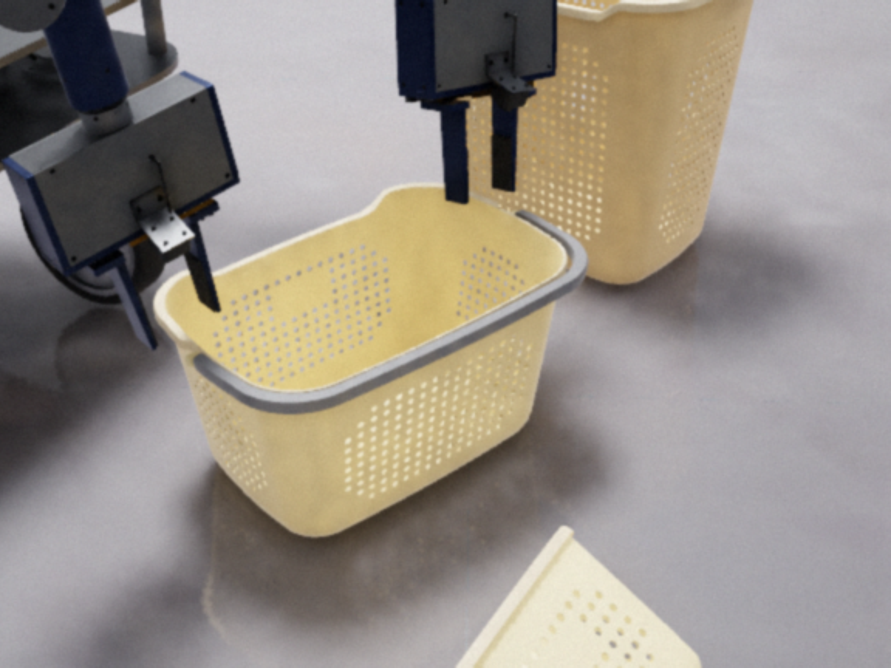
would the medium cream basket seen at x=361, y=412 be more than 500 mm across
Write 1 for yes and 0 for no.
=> 0
